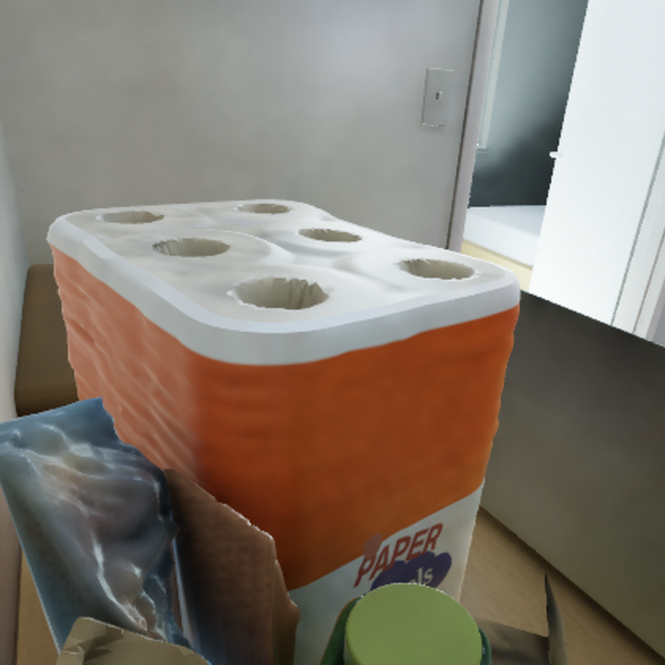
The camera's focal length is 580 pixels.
What's nearer the camera in this picture, pixel (x=548, y=463) or the blue snack bag near (x=90, y=498)?
blue snack bag near (x=90, y=498)
What is the distance between the camera and pixel (x=89, y=601) in m? A rough figure will do. Just the number.
0.22
distance from camera to pixel (x=552, y=642) in m? A rough figure will do. Just the number.
0.31
So how far away from us is pixel (x=365, y=105) in this picture in m? A rough figure will do. Just the number.
1.35
Give me the depth of pixel (x=392, y=409). Use m. A rough figure will do. Just the number.
0.30
Given pixel (x=608, y=353) and pixel (x=100, y=364), return the one farther from the camera.
pixel (x=608, y=353)
How far is the blue snack bag near (x=90, y=498) to pixel (x=89, y=601) in m? A rough figure will do. Just the number.
0.04
Let me check the distance from pixel (x=608, y=353) to pixel (x=365, y=105). Use m. A rough figure will do. Just the number.
1.04
